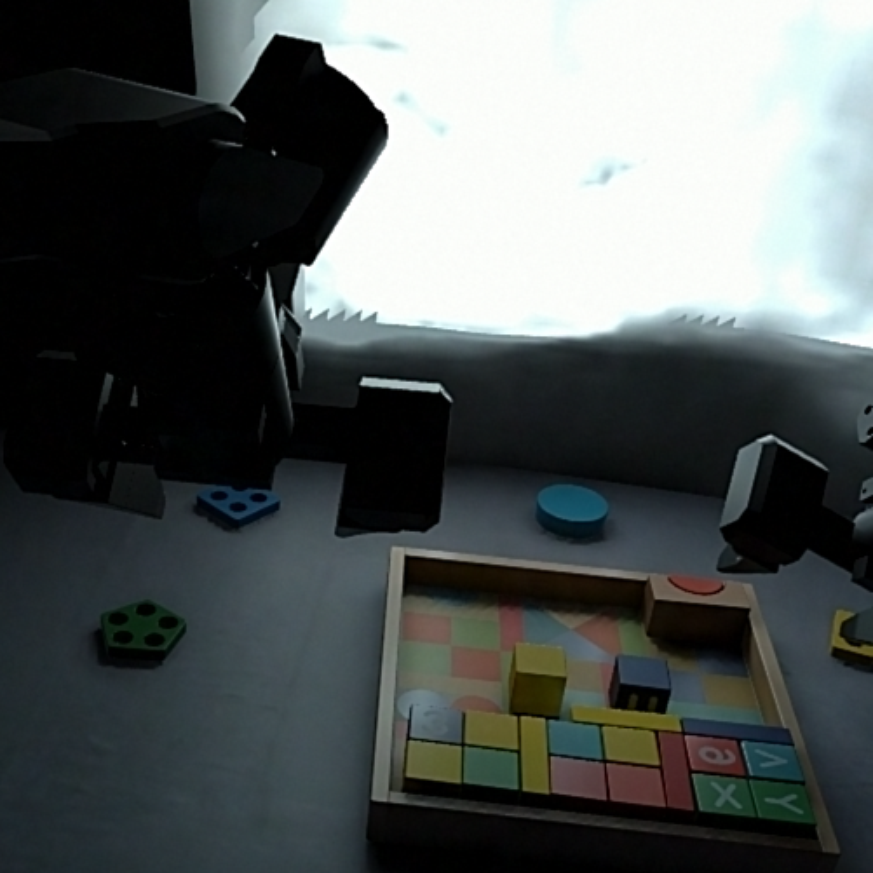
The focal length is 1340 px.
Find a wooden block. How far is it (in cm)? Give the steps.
Location: (717, 619)
Edges: (641, 604), (748, 614)
Span in the image = sqrt((748 - 641)**2 + (614 - 604)**2) = 107 px
Real span ~ 6.6 cm
Distance = focal length * real span / span in the image = 1340 * 6.6 / 107 = 82.7 cm
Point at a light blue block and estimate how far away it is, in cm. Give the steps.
Location: (577, 734)
Edges: (547, 737), (602, 744)
Span in the image = sqrt((602 - 547)**2 + (744 - 737)**2) = 55 px
Real span ~ 2.9 cm
Distance = focal length * real span / span in the image = 1340 * 2.9 / 55 = 70.7 cm
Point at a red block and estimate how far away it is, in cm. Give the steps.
Location: (581, 786)
Edges: (549, 784), (606, 786)
Span in the image = sqrt((606 - 549)**2 + (786 - 784)**2) = 57 px
Real span ~ 2.9 cm
Distance = focal length * real span / span in the image = 1340 * 2.9 / 57 = 68.2 cm
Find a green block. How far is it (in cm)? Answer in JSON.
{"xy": [715, 812], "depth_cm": 67.0}
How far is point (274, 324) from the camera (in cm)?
49.0
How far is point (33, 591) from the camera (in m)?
0.85
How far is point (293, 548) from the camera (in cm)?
91.6
